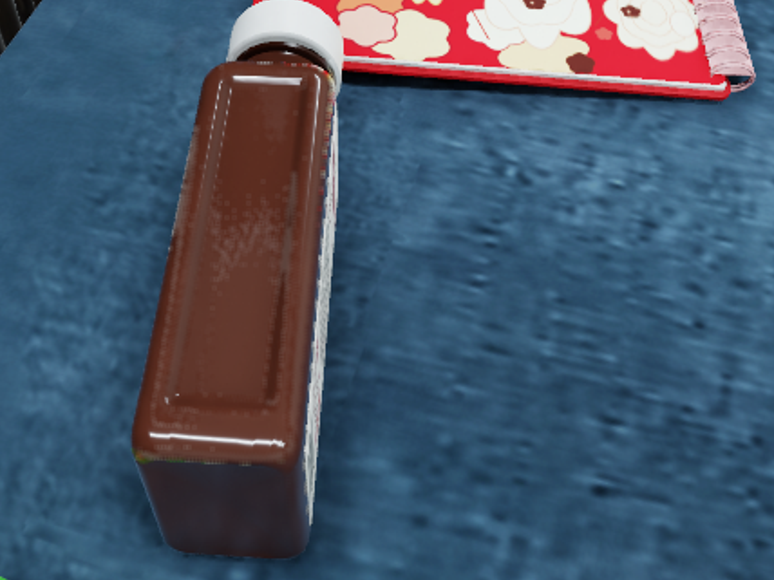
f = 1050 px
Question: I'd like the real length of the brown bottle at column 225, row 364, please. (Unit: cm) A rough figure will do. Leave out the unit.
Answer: 15

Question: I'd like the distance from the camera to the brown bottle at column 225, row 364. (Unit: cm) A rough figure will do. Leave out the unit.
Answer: 23

